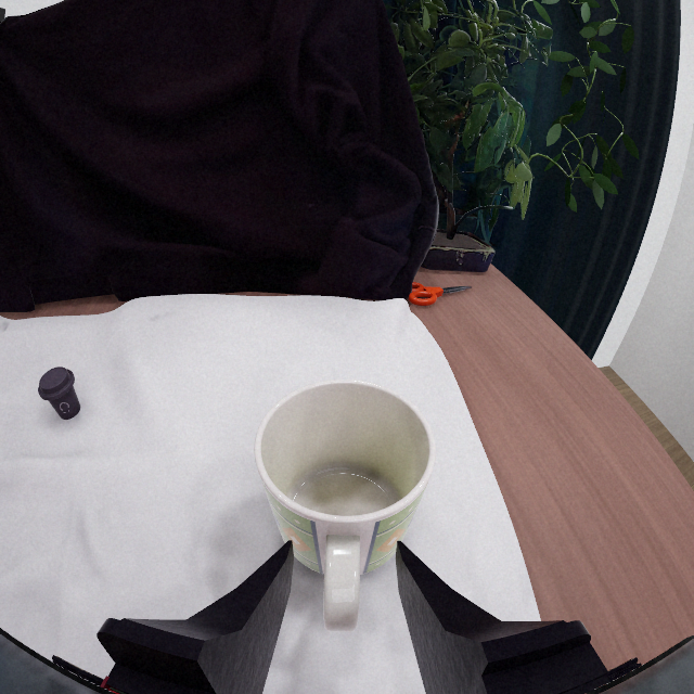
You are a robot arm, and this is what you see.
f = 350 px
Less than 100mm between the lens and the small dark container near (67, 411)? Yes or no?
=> No.
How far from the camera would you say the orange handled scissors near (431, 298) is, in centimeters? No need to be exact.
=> Approximately 44cm.
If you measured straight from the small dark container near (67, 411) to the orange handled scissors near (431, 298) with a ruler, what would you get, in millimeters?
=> Approximately 424mm.
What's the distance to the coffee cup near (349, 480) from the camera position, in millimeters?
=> Approximately 214mm.
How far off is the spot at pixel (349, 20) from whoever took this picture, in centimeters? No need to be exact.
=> Approximately 28cm.
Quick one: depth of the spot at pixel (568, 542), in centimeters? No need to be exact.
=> Approximately 19cm.
